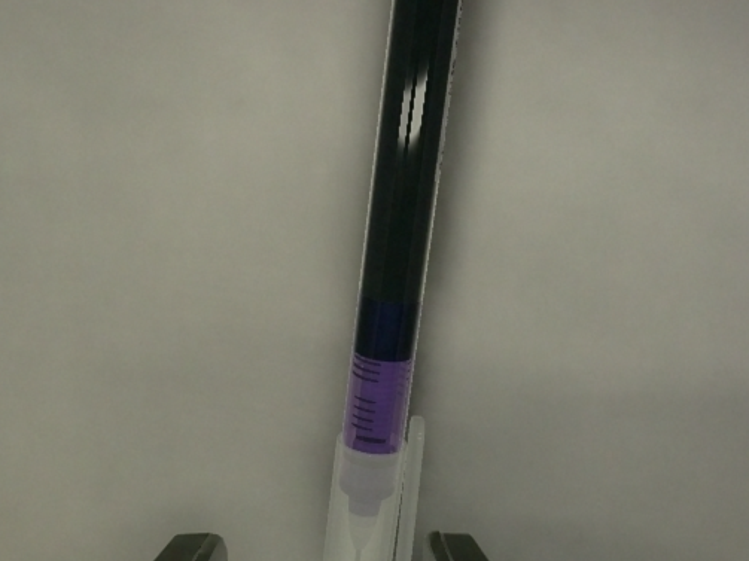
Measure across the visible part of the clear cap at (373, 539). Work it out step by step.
True size ≈ 1.5 cm
Edge pixels: (326, 534), (412, 544)
Apparent size = √((412 - 326)² + (544 - 534)²) = 87 px
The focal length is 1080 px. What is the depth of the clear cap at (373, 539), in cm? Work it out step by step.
Distance from the camera = focal length · true size / apparent size = 1080 · 1.5 / 87 = 18.6 cm
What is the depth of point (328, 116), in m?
0.169
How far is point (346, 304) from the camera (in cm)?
17.8
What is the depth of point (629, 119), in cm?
16.8
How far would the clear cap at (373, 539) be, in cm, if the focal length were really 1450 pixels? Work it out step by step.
Distance from the camera = focal length · true size / apparent size = 1450 · 1.5 / 87 = 25.0 cm
